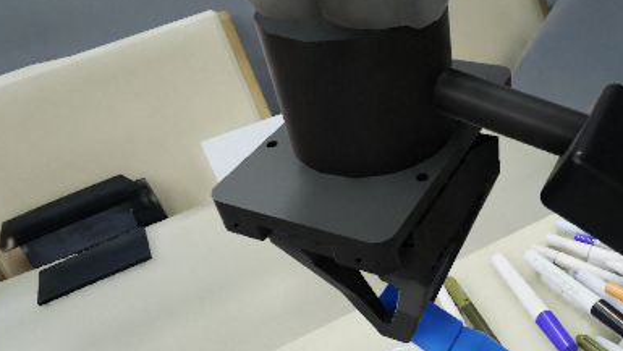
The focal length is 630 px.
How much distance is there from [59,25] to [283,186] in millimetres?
1539

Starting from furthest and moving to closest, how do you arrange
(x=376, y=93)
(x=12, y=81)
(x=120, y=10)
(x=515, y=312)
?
(x=120, y=10) → (x=12, y=81) → (x=515, y=312) → (x=376, y=93)

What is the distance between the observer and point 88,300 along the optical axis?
4.327 ft

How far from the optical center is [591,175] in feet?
0.503

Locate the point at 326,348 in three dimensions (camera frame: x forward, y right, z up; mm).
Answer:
(595, 15, -164)

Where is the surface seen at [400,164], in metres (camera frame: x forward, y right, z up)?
(0.193, 0.028, 0.003)

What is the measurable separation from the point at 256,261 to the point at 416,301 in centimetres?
107.1

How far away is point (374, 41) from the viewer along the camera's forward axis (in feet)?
0.558

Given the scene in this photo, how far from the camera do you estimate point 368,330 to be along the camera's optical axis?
598 mm

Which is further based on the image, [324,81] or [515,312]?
[515,312]

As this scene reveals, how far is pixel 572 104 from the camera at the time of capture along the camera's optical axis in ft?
4.158

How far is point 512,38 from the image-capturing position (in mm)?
1662

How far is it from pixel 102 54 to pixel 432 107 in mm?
1459

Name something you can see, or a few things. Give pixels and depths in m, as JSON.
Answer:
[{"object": "white marker", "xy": [504, 270], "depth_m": 0.592}]

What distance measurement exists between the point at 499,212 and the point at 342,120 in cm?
106.2

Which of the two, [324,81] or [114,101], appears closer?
[324,81]

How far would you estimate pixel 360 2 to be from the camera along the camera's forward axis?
16.3 centimetres

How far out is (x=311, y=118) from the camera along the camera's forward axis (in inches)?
7.48
